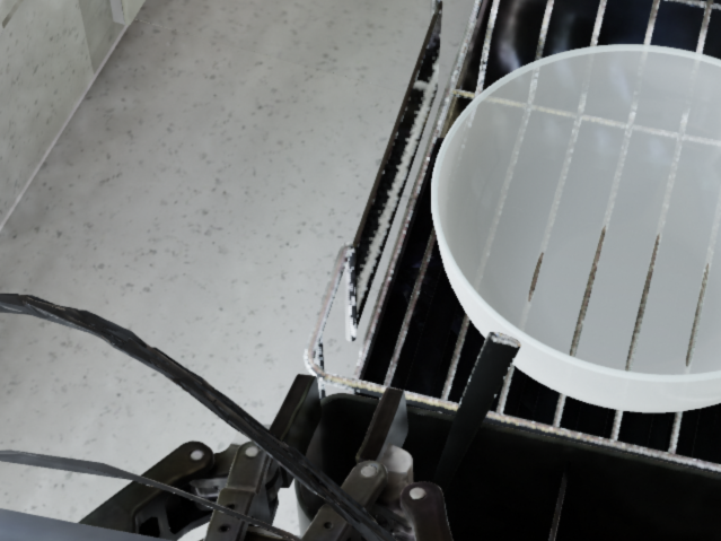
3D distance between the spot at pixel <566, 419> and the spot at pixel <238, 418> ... 35 cm
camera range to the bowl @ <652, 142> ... 83 cm
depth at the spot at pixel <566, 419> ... 80 cm
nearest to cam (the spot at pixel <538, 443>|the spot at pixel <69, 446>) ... The spot at pixel <538, 443>
